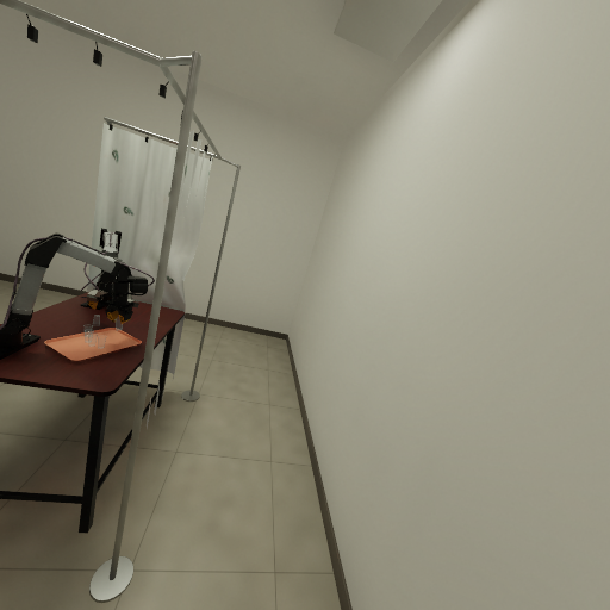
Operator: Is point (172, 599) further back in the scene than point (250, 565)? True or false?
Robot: False
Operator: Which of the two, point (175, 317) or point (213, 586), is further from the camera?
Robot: Point (175, 317)
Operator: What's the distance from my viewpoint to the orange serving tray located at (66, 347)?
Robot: ~1.119 m
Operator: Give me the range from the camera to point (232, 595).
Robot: ~1.094 m
